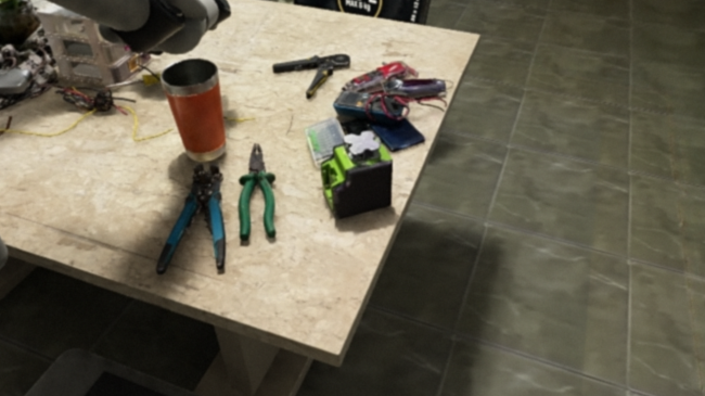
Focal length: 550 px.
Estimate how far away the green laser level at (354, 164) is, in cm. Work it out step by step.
Real size ~ 12.4 cm
Endpoints: (347, 134), (366, 212)
Apparent size = sqrt((366 - 347)**2 + (212 - 134)**2) = 80 px
Depth = focal length * real size / apparent size = 550 * 12.4 / 80 = 85.2 cm
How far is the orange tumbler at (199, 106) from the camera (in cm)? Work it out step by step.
Real size ~ 17.1 cm
Endpoints: (184, 59), (216, 157)
Apparent size = sqrt((216 - 184)**2 + (157 - 59)**2) = 103 px
Depth = focal length * real size / apparent size = 550 * 17.1 / 103 = 91.3 cm
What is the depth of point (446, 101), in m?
1.09
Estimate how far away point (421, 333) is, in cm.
148.0
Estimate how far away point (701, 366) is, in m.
1.41
